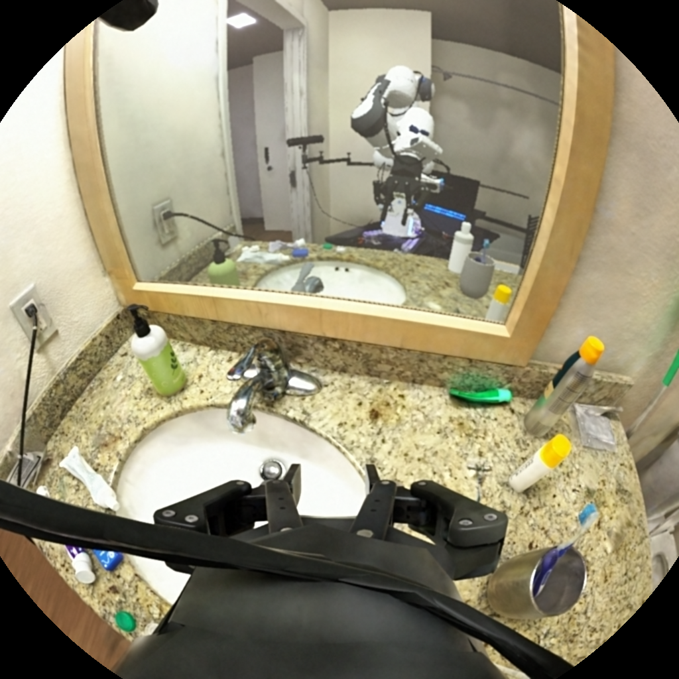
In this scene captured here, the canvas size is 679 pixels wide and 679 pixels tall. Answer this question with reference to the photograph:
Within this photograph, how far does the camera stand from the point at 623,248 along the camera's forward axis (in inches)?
9.11

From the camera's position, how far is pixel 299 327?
442mm

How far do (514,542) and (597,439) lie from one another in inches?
10.86

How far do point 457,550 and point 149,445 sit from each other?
534 millimetres

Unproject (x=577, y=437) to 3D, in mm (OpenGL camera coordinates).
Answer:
(436, -180, -355)

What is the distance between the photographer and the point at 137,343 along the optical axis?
14.29 inches

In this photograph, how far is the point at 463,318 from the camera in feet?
1.228

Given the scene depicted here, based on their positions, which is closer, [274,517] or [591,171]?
[274,517]

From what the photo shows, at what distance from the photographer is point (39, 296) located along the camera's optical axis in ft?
0.993

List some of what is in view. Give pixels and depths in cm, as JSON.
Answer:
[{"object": "grey spray can", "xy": [543, 409], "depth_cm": 34.2}, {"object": "white tube", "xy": [71, 460], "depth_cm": 28.4}, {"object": "metal tap", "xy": [268, 386], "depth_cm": 41.3}, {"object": "white bottle", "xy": [530, 475], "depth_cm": 27.5}, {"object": "silver flat packet", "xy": [601, 438], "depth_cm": 33.6}, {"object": "faucet", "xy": [270, 352], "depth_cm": 39.4}]

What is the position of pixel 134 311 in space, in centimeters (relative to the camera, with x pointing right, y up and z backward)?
(-31.5, 4.3, -34.5)

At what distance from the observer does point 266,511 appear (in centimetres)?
11.9

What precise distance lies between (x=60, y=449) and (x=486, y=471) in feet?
2.515

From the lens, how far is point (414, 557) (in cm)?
4.4

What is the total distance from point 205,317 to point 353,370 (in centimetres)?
29.2

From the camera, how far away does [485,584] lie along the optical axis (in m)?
0.214

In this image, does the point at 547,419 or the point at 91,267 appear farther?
the point at 91,267
